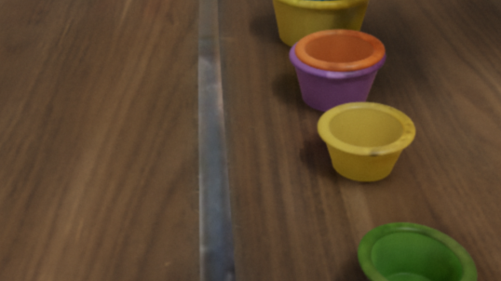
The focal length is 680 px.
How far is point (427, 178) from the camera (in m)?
0.40
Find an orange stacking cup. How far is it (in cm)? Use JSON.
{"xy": [352, 46], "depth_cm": 48.8}
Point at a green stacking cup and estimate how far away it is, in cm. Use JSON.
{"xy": [393, 259], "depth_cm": 33.4}
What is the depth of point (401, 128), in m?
0.40
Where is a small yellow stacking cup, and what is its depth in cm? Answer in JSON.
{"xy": [378, 137], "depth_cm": 42.3}
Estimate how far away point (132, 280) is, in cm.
34.9
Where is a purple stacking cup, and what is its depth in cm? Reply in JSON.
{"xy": [321, 94], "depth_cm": 46.5}
